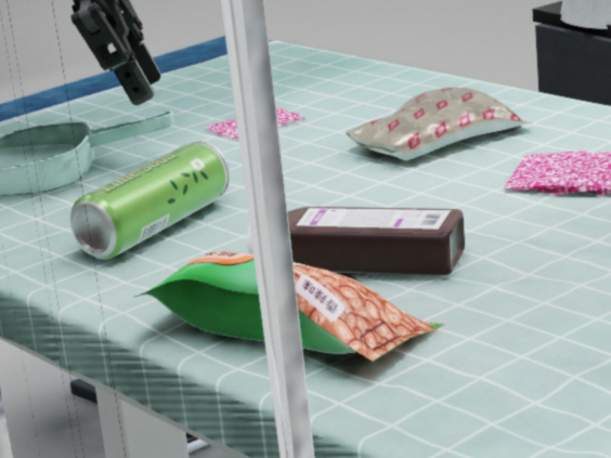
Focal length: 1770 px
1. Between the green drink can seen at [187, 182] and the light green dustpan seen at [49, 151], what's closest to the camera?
the green drink can
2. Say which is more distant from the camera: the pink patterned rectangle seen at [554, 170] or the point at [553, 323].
the pink patterned rectangle seen at [554, 170]
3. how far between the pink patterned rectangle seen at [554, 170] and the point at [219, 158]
0.28 m
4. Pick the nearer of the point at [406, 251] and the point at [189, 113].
the point at [406, 251]
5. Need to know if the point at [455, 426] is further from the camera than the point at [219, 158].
no
